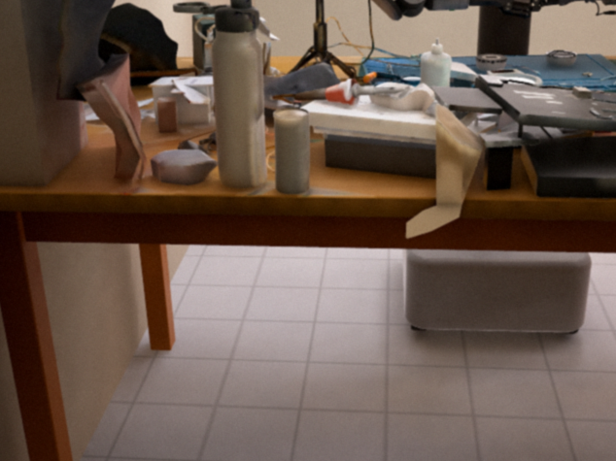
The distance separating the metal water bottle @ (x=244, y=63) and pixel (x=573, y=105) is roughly 1.6 feet.
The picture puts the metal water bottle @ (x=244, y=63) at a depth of 3.9 feet.
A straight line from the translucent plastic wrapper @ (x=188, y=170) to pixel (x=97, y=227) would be 0.6 feet long.
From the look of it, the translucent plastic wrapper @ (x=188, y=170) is 4.2 feet from the camera.
